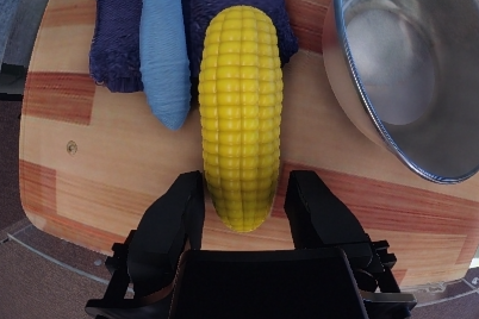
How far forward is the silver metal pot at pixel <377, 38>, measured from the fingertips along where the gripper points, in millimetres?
Around 39 millimetres to go.
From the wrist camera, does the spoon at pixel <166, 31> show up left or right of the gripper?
Pretty sure it's left.
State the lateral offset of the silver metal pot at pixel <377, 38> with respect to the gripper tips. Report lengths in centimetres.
For the silver metal pot at pixel <377, 38>: 7.2 centimetres to the right.
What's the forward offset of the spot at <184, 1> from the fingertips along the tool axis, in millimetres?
It's 31 millimetres.
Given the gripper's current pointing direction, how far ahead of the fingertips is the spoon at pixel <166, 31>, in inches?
Roughly 0.6 inches.
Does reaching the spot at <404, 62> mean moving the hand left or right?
Easy: right.
